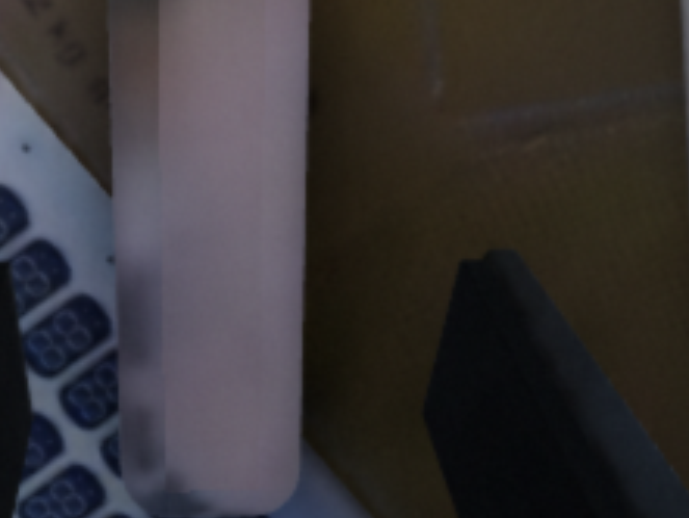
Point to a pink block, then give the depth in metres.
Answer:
(207, 157), 0.110 metres

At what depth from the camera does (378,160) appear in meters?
0.14

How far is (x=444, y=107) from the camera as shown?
142 mm

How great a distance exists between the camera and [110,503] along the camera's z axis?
0.15 m

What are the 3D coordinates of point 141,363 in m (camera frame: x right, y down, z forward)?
(-0.031, 0.016, 0.116)

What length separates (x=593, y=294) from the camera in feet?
0.52

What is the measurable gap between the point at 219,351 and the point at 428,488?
64 millimetres

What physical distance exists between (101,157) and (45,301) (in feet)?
0.09

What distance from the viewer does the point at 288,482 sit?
0.13m

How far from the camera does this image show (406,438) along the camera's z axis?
0.16 metres

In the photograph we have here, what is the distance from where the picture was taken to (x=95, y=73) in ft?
0.42

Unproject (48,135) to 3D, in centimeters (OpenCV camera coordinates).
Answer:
(-5.2, -2.2, 12.7)

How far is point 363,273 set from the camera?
14.7 centimetres

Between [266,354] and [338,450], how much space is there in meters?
0.04

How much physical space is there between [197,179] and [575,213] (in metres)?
0.07
